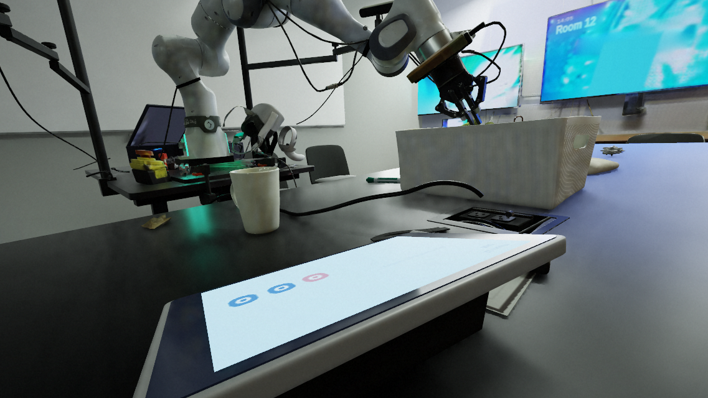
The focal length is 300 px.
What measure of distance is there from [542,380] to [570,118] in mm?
512

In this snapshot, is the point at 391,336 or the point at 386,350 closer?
the point at 391,336

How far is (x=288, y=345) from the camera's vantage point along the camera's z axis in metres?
0.12

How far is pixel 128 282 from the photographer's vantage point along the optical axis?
34.3cm

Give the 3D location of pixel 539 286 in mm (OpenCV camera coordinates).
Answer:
(186, 89, 306)

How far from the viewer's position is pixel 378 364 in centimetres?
18.1

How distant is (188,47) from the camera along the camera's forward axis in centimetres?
92.5

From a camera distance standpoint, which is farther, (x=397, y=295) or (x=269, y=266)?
(x=269, y=266)

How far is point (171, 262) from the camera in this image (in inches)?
15.73

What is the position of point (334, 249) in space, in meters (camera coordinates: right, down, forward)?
(-0.029, 0.074, 0.425)

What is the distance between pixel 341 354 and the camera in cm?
12.3

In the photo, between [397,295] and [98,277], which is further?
[98,277]

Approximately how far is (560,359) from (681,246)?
0.33 meters

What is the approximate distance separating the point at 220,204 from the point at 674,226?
878 mm

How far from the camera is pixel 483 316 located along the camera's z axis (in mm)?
237

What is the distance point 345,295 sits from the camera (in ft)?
0.56

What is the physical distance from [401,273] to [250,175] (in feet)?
1.14

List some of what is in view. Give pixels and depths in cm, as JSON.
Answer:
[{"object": "black cable", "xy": [393, 194], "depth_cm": 49.1}, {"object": "white cup", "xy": [264, 207], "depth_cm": 48.7}, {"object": "emergency stop button", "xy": [141, 167], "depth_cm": 86.6}, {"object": "vr headset", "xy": [269, 120], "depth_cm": 106.3}, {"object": "vr controller", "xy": [287, 151], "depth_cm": 116.6}, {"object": "white tablet", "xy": [290, 332], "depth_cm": 13.3}]
